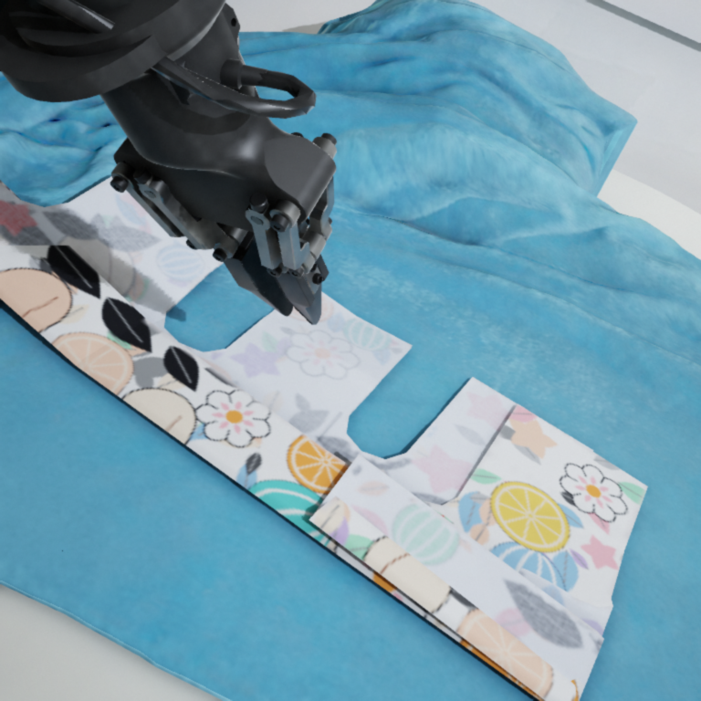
Tell me the distance from the camera to the spot at (x=422, y=587). 379 mm.
For the spot at (x=545, y=674) and the spot at (x=482, y=34), whose distance to the camera is larger? The spot at (x=482, y=34).
How far does the camera sit from the spot at (x=546, y=481)? 475 mm.
From the camera's point of view, is the spot at (x=430, y=172) more than 1500 mm away? No.
Which is the far one, the spot at (x=547, y=686) or the spot at (x=695, y=528)? The spot at (x=695, y=528).
